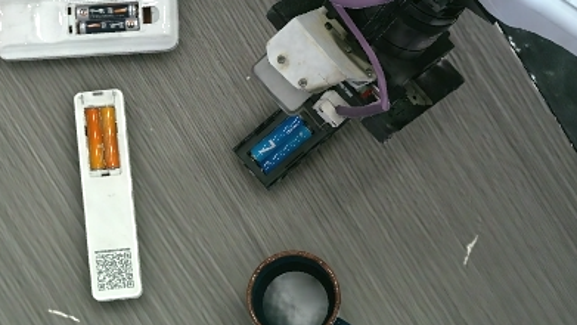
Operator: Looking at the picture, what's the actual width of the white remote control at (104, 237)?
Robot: around 0.1 ft
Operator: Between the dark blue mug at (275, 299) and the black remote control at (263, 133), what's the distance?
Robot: around 0.4 ft
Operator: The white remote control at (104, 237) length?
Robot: around 0.5 ft
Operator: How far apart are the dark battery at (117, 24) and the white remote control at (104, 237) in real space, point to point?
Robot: around 0.5 ft
